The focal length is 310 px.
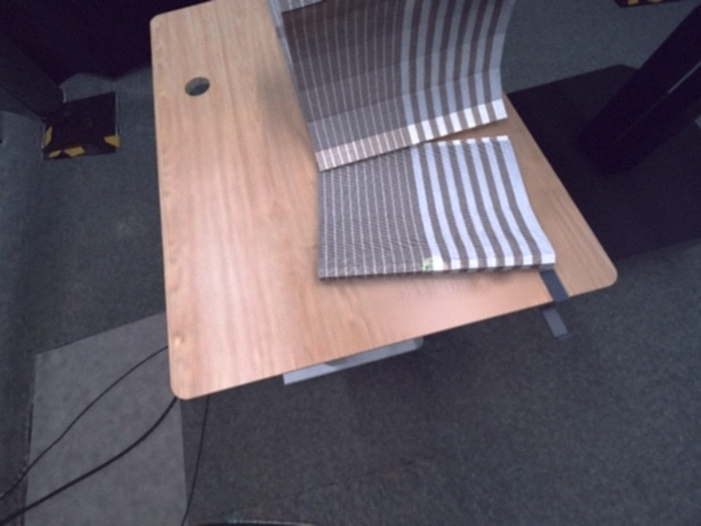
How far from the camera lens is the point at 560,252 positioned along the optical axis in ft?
1.434

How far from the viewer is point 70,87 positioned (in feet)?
4.810

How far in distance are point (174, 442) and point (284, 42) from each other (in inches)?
43.98

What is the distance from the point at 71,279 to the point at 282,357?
1.218m

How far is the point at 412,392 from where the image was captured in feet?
3.142

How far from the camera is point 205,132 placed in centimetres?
52.8

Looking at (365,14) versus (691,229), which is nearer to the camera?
(365,14)

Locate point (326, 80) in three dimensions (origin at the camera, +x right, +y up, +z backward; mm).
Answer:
(-36, 256, -431)

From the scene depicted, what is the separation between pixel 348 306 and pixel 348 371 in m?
0.633

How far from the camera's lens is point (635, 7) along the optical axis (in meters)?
1.515

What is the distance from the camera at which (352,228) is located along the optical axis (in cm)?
44.5

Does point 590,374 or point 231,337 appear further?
point 590,374

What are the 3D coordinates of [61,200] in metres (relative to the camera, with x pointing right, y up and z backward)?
(-1.242, 0.265, -1.231)

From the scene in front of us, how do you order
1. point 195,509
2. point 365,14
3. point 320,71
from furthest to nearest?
point 195,509 > point 320,71 > point 365,14

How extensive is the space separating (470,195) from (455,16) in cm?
23.2

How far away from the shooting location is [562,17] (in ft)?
4.954

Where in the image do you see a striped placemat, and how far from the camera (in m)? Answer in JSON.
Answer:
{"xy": [465, 190], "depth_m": 0.467}

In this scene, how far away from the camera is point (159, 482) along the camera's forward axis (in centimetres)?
87.8
